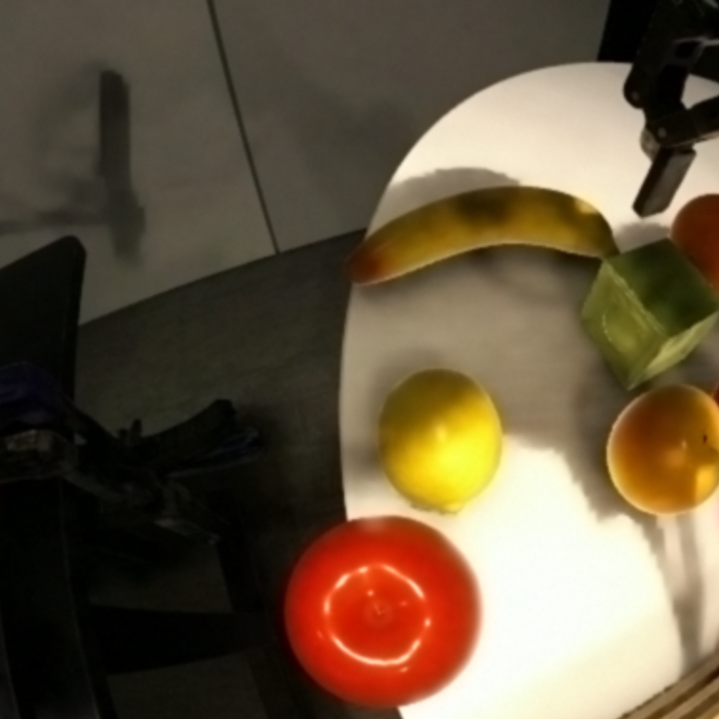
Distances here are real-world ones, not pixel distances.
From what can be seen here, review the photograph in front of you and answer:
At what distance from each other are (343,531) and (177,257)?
3.920 feet

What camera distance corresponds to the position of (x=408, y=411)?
0.176 meters

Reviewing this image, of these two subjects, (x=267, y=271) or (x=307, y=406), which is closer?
(x=307, y=406)

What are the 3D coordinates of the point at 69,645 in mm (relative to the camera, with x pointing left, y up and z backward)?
(144, -137, -161)

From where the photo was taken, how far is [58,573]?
0.593 ft

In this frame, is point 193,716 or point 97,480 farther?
point 193,716

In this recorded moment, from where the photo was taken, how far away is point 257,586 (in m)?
0.756

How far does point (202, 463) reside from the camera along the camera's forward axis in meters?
0.288

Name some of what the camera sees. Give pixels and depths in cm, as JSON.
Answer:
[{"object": "red apple", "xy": [421, 619], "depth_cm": 11.9}, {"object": "yellow banana", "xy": [455, 227], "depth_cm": 25.1}, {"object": "green block", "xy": [655, 331], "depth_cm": 19.0}, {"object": "yellow lemon", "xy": [421, 434], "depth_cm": 16.9}, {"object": "yellow-orange fruit", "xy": [653, 459], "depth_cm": 15.7}]

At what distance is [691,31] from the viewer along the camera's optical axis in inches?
3.88

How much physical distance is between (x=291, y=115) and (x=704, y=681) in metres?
1.128

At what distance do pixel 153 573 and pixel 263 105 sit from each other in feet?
3.484

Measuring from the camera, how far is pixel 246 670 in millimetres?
761

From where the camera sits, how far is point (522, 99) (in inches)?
15.36

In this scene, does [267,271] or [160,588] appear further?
[267,271]

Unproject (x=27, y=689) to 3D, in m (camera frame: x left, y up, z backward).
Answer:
(0.173, -0.164, -0.146)

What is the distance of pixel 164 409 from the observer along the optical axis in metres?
1.078

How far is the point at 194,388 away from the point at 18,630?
38.13 inches
